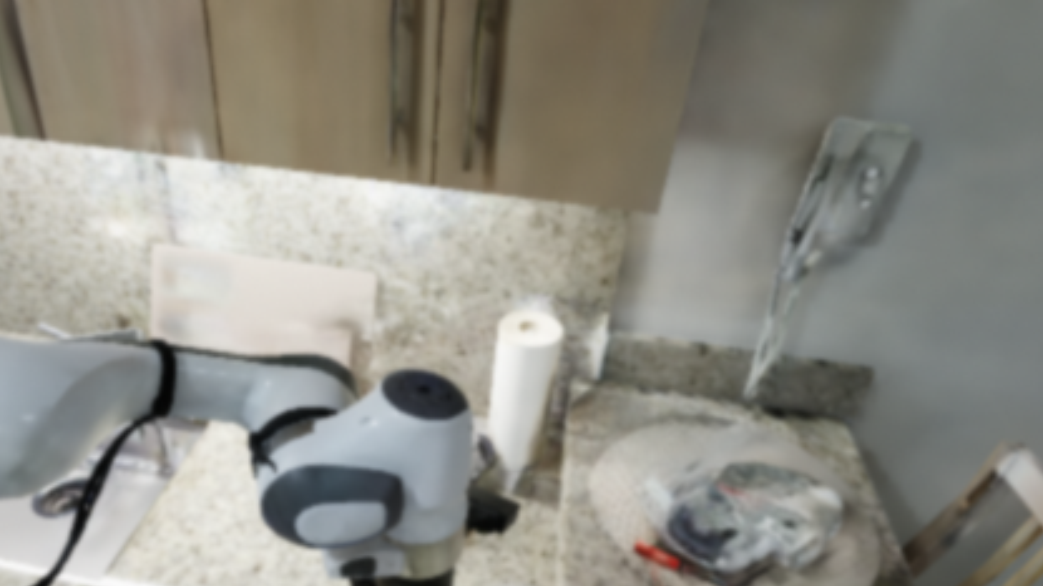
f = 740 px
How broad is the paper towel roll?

10.2 cm

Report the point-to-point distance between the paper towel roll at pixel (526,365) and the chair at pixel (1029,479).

77.3 cm

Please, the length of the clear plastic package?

28.0 cm

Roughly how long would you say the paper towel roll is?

28.3 cm

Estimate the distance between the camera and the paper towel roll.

122.8 cm

